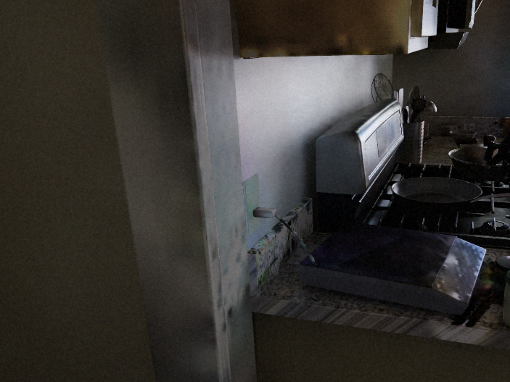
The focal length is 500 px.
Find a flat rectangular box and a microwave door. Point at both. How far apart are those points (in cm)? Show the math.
Flat rectangular box: pixel (454, 264), depth ≈ 109.1 cm
Microwave door: pixel (461, 11), depth ≈ 113.0 cm
Offset in the image plane ≈ 56.6 cm
Depth offset = 113.0 − 109.1 = 3.9 cm
Total distance = √(offset in the image plane² + depth offset²) = √(56.6² + 3.9²) = 56.7 cm
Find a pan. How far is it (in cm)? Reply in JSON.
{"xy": [419, 193], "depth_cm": 162.1}
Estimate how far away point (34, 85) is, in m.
1.392
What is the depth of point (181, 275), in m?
0.860
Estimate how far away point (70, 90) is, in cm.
136.3
